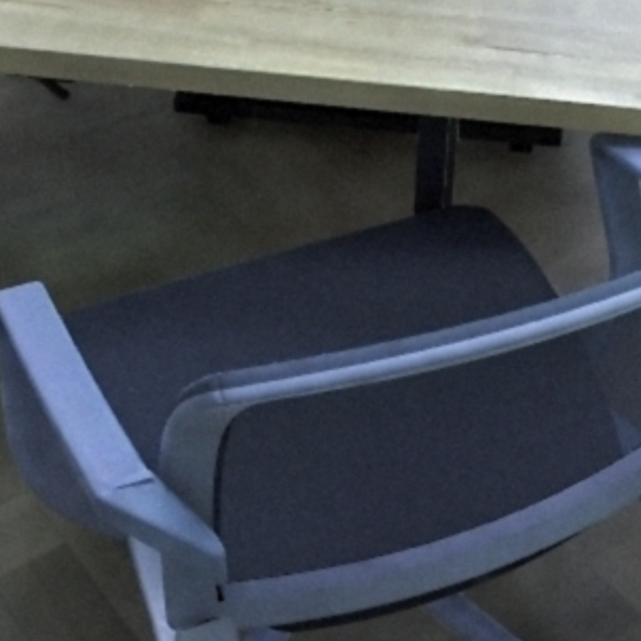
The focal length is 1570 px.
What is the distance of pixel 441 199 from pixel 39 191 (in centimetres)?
88.2

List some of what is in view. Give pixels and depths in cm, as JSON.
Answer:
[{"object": "office chair", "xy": [405, 381], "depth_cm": 106.1}]

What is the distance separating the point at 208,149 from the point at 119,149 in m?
0.13

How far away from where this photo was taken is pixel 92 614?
5.870 ft

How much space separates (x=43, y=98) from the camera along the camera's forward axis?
8.170ft

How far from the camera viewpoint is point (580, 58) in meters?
1.40

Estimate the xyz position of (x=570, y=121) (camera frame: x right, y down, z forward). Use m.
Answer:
(0.220, -0.176, 1.366)

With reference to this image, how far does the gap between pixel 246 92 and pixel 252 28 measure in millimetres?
71

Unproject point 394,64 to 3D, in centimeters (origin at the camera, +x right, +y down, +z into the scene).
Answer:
(6.6, -22.9, 139.1)

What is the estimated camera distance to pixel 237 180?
92.28 inches

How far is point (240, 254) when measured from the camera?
2224 mm

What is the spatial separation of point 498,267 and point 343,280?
151 mm

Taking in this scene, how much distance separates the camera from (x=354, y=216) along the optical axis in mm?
2285

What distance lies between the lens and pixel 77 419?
111.1cm

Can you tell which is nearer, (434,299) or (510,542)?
(510,542)

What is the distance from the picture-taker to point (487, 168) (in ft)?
7.77

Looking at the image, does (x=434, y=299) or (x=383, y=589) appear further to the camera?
(x=434, y=299)
